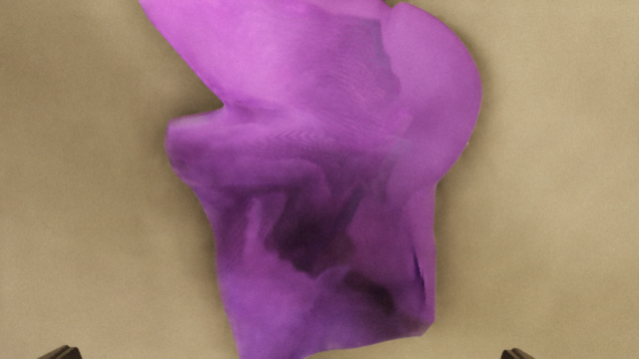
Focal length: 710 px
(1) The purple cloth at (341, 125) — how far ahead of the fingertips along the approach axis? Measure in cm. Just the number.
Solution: 4.3
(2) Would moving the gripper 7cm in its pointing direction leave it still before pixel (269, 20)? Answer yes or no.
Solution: no
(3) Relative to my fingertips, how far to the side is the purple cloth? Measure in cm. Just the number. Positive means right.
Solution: 1.1
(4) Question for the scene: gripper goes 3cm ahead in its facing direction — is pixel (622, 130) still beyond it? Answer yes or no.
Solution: yes
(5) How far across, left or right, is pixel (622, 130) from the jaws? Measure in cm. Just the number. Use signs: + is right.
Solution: 8.1
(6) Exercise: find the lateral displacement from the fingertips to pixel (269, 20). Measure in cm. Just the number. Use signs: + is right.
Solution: -0.4
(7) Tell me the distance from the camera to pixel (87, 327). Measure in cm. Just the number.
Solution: 21.6
